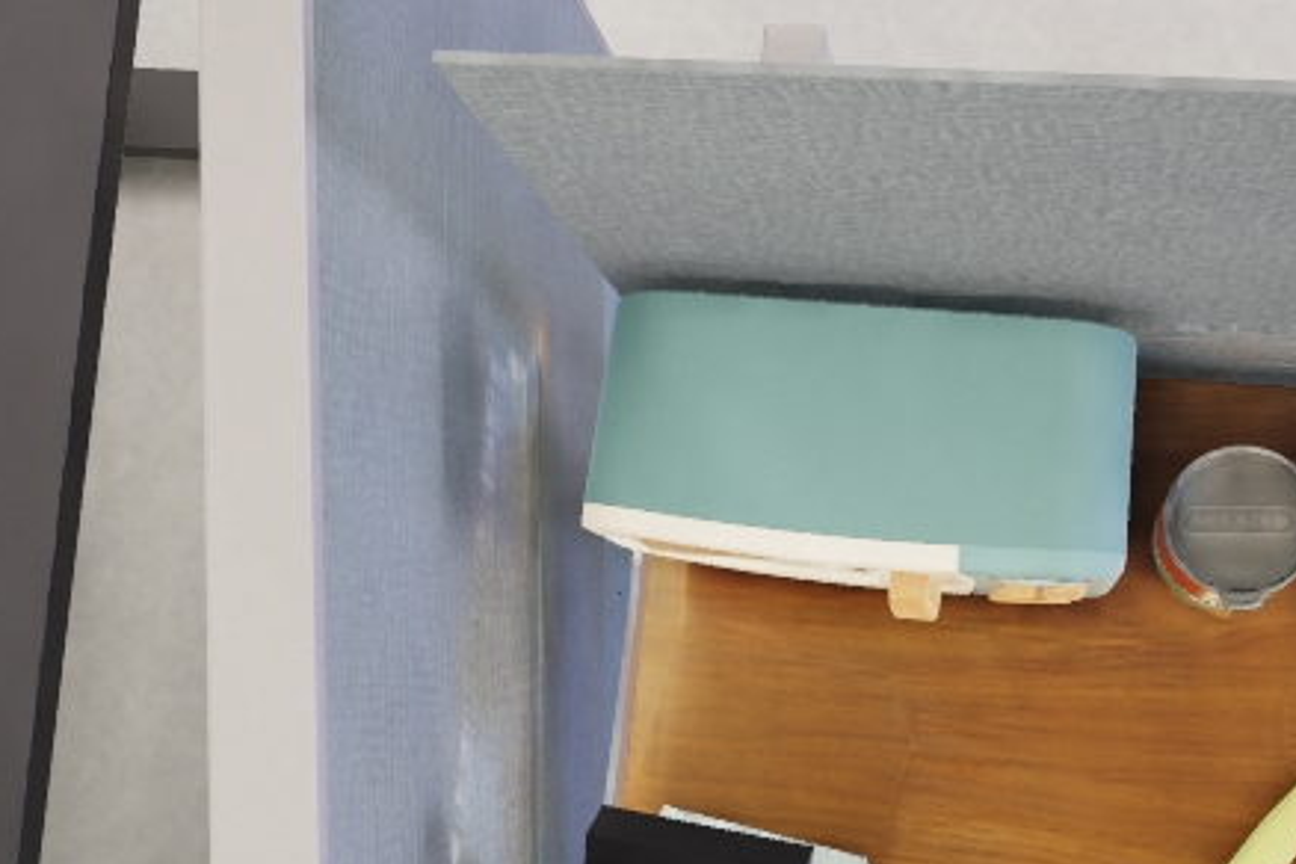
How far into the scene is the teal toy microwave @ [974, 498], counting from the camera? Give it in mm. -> 907 mm
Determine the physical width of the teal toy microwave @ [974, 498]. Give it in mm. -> 228 mm
